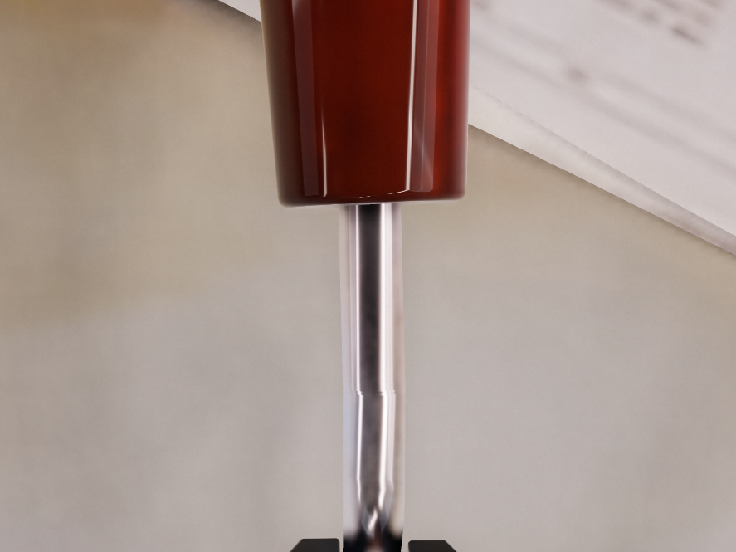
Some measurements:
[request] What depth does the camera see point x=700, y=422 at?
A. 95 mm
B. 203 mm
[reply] B. 203 mm
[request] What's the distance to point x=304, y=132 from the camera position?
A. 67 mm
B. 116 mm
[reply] B. 116 mm
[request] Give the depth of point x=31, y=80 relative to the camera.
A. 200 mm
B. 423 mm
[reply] A. 200 mm
